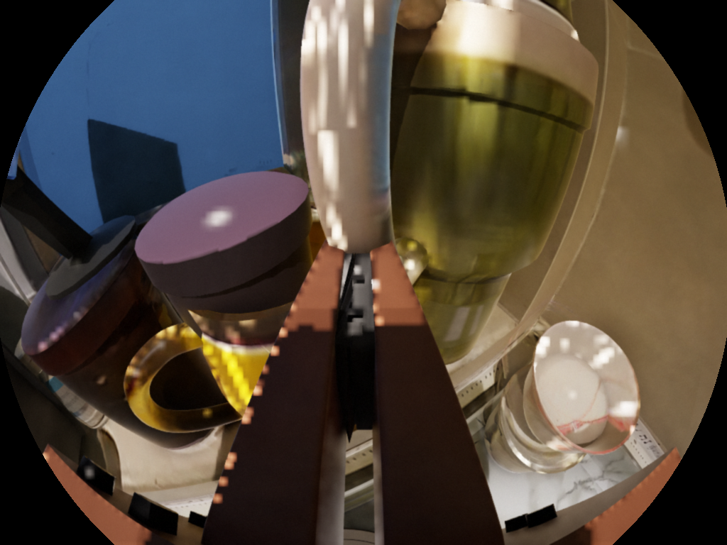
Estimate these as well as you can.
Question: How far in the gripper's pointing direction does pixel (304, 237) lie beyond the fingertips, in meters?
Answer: 0.012 m.

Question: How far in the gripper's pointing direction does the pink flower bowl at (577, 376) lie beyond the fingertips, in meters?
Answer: 0.023 m.

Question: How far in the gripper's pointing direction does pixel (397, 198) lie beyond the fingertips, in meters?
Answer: 0.024 m.

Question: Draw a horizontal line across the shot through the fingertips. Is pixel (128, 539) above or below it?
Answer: Below.

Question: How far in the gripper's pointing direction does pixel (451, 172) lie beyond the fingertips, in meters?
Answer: 0.013 m.

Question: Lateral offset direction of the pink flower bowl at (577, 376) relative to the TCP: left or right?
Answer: Right.

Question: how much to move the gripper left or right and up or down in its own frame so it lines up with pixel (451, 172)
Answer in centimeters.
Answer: Right: 2.6 cm and up: 2.6 cm.

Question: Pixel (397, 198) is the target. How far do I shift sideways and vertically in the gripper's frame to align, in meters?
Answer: Right: 0.012 m and up: 0.015 m.

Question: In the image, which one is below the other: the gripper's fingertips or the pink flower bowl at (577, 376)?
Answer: The pink flower bowl at (577, 376).

